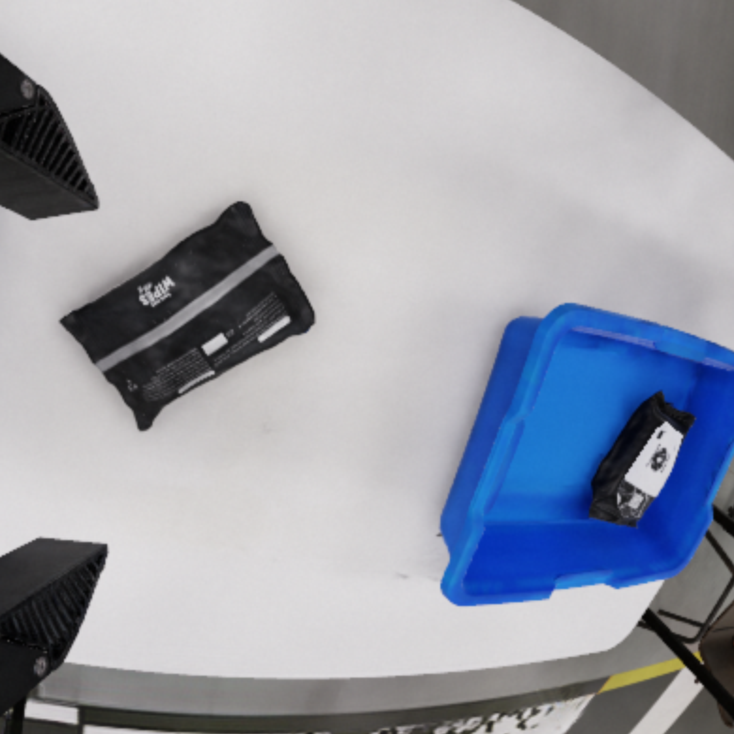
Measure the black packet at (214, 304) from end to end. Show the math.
Real span ~ 13.4 cm
Endpoints: (104, 378), (283, 258)
Span in the image = sqrt((283 - 104)**2 + (378 - 258)**2) = 216 px
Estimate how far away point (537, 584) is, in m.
0.417
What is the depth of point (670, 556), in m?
0.472
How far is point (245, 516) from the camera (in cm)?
41.7
